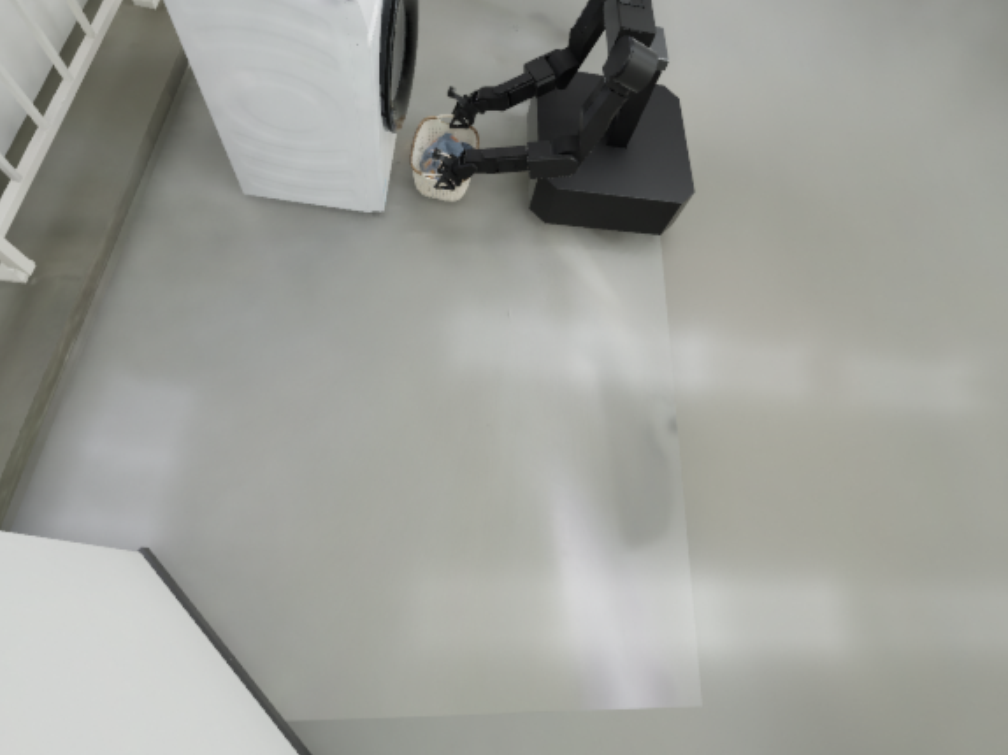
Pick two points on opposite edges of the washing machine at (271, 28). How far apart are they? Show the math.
True size ≈ 74.4 cm
Edges: (176, 28), (417, 28)
Apparent size = 417 - 176 = 241 px
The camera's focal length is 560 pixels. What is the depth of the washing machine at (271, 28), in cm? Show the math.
Distance from the camera = focal length × true size / apparent size = 560 × 74.4 / 241 = 172.9 cm
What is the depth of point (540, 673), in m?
1.599
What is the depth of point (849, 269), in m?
2.483
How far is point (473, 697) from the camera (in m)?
1.541
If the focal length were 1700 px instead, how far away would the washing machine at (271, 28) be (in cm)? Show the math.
Distance from the camera = focal length × true size / apparent size = 1700 × 74.4 / 241 = 524.8 cm
